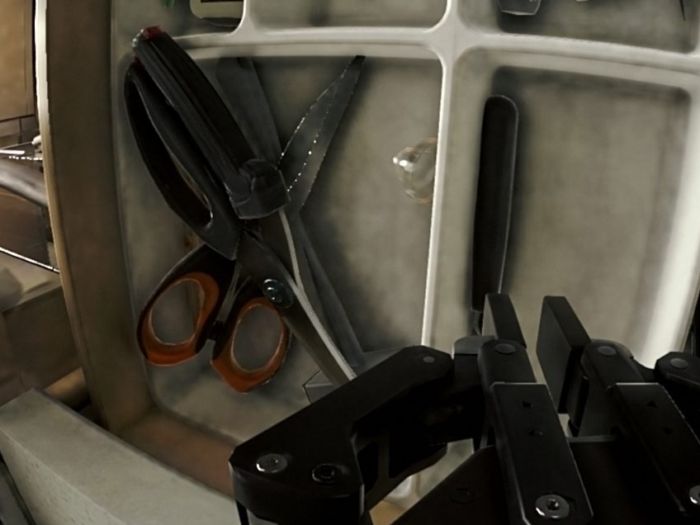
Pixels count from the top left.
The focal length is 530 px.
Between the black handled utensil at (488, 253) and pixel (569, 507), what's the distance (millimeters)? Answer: 165 millimeters
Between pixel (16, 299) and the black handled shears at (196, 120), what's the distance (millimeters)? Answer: 177 millimeters
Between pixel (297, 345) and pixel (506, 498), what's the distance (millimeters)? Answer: 246 millimeters
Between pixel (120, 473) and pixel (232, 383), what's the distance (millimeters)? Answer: 112 millimeters
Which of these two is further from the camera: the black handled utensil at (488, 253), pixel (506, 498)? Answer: the black handled utensil at (488, 253)
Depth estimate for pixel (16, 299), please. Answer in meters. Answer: 0.283 meters
